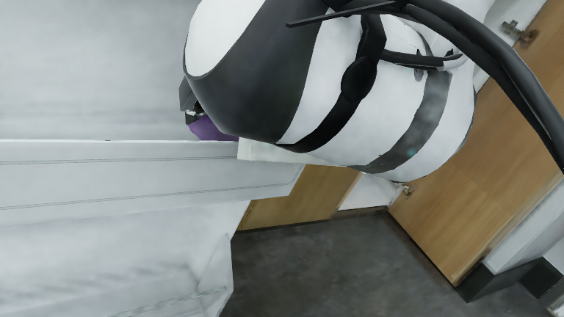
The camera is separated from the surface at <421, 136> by twenty-five centimetres.
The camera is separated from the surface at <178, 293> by seventy-eight centimetres.
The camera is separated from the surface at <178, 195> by forty-seven centimetres.
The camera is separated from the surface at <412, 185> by one hundred sixty-two centimetres.
